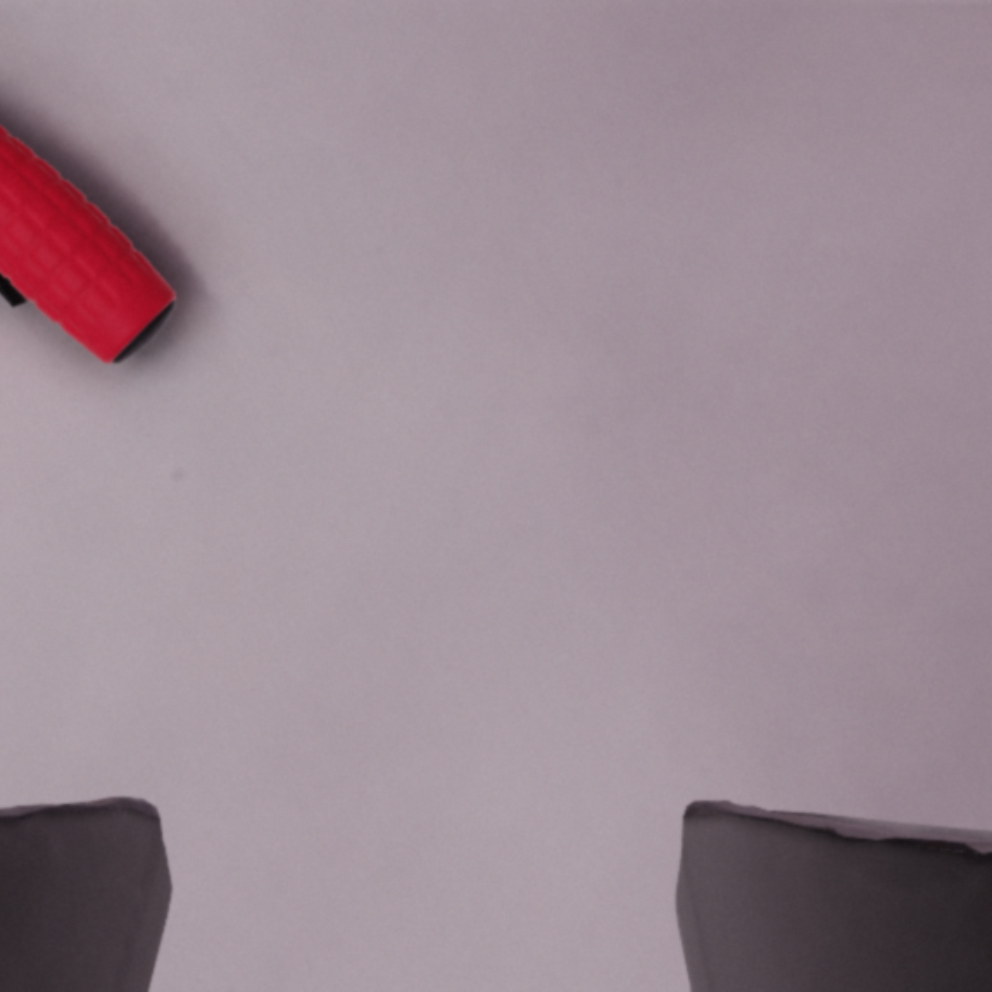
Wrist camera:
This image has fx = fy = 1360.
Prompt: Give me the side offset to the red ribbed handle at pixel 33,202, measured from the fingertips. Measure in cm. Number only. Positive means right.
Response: -8.2

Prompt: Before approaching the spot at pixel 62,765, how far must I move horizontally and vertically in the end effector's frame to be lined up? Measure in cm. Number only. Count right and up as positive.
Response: [-8.1, -11.1]

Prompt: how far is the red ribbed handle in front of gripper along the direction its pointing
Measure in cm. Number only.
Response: 17.2

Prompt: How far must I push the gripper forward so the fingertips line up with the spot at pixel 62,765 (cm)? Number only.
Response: 12.8

